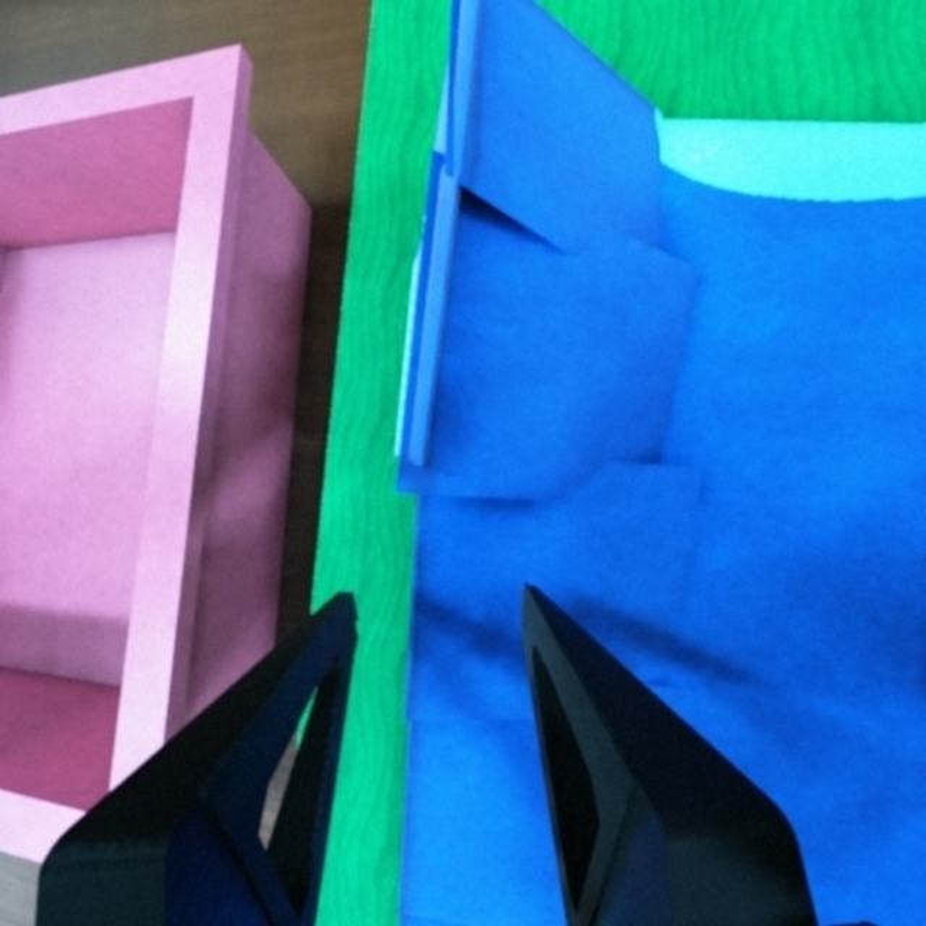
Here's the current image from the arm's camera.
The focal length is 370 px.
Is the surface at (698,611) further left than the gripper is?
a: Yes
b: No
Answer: b: No
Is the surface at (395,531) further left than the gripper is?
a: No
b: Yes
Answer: b: Yes
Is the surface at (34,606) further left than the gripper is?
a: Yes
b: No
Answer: a: Yes
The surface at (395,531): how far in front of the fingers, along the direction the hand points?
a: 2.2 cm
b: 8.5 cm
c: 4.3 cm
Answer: c: 4.3 cm
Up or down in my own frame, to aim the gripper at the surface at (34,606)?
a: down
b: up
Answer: a: down
